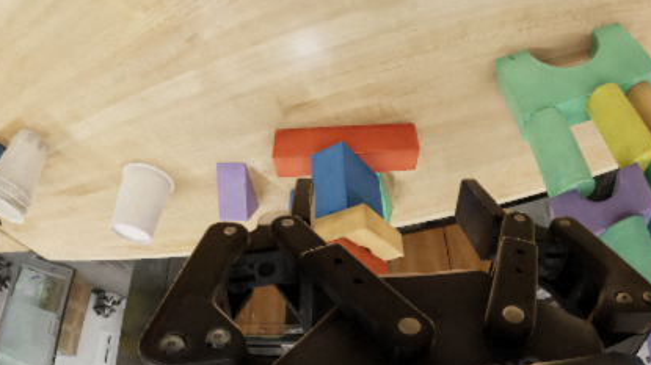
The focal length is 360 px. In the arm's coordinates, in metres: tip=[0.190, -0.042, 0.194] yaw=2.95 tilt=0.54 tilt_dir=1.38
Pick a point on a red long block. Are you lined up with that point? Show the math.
Red long block: pixel (363, 141)
Where the gripper would land: (359, 14)
Gap right in the image ≈ 0.014 m
Gap up in the image ≈ -0.131 m
Image right, in the arm's axes = (cos(yaw), sin(yaw)) = (cos(2.95), sin(2.95)) = (-0.982, 0.190)
Image up, in the arm's axes = (-sin(yaw), cos(yaw)) = (-0.190, -0.982)
Move = gap right · image right + gap up · image up = 0.014 · (-0.982, 0.190) + (-0.131) · (-0.190, -0.982) = (0.011, 0.131) m
Goal = tip + move = (0.190, -0.042) + (0.011, 0.131) = (0.201, 0.089) m
Length of the move = √(0.011² + 0.131²) = 0.131 m
Lined up (within 0.02 m)? 0.131 ≥ 0.02, so no
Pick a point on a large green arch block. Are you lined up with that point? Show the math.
Large green arch block: pixel (520, 72)
Where the gripper would land: (359, 14)
Gap right in the image ≈ 0.149 m
Gap up in the image ≈ -0.029 m
Image right, in the arm's axes = (cos(yaw), sin(yaw)) = (cos(2.95), sin(2.95)) = (-0.982, 0.190)
Image up, in the arm's axes = (-sin(yaw), cos(yaw)) = (-0.190, -0.982)
Move = gap right · image right + gap up · image up = 0.149 · (-0.982, 0.190) + (-0.029) · (-0.190, -0.982) = (-0.141, 0.057) m
Goal = tip + move = (0.190, -0.042) + (-0.141, 0.057) = (0.049, 0.015) m
Length of the move = √((-0.141)² + 0.057²) = 0.152 m
Lined up (within 0.02 m)? 0.152 ≥ 0.02, so no
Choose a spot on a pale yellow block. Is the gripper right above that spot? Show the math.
Pale yellow block: pixel (336, 226)
Where the gripper would land: (359, 14)
Gap right in the image ≈ -0.016 m
Gap up in the image ≈ -0.117 m
Image right, in the arm's axes = (cos(yaw), sin(yaw)) = (cos(2.95), sin(2.95)) = (-0.982, 0.190)
Image up, in the arm's axes = (-sin(yaw), cos(yaw)) = (-0.190, -0.982)
Move = gap right · image right + gap up · image up = -0.016 · (-0.982, 0.190) + (-0.117) · (-0.190, -0.982) = (0.038, 0.112) m
Goal = tip + move = (0.190, -0.042) + (0.038, 0.112) = (0.228, 0.070) m
Length of the move = √(0.038² + 0.112²) = 0.118 m
Lined up (within 0.02 m)? 0.118 ≥ 0.02, so no
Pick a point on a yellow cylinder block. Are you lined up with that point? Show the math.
Yellow cylinder block: pixel (625, 148)
Where the gripper would land: (359, 14)
Gap right in the image ≈ 0.193 m
Gap up in the image ≈ -0.005 m
Image right, in the arm's axes = (cos(yaw), sin(yaw)) = (cos(2.95), sin(2.95)) = (-0.982, 0.190)
Image up, in the arm's axes = (-sin(yaw), cos(yaw)) = (-0.190, -0.982)
Move = gap right · image right + gap up · image up = 0.193 · (-0.982, 0.190) + (-0.005) · (-0.190, -0.982) = (-0.189, 0.042) m
Goal = tip + move = (0.190, -0.042) + (-0.189, 0.042) = (0.001, 0.000) m
Length of the move = √((-0.189)² + 0.042²) = 0.194 m
Lined up (within 0.02 m)? 0.194 ≥ 0.02, so no
